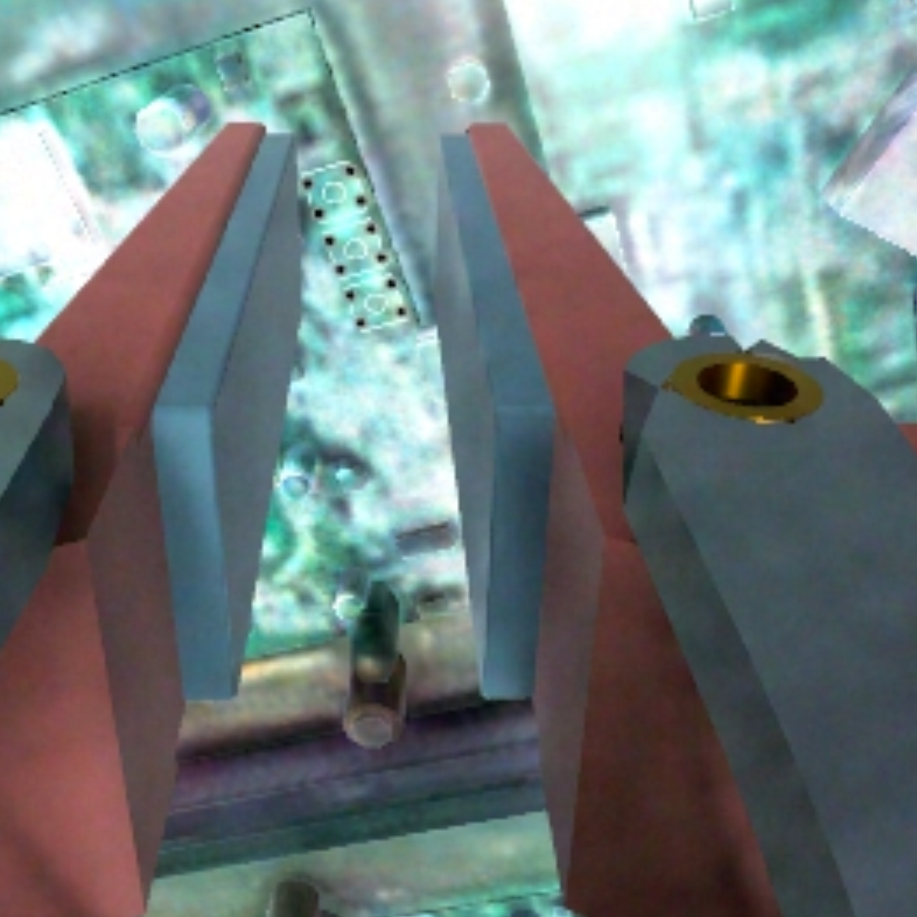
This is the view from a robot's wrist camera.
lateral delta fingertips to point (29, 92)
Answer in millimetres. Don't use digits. forty-five millimetres left
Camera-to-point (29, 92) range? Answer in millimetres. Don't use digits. one hundred thirty-nine millimetres
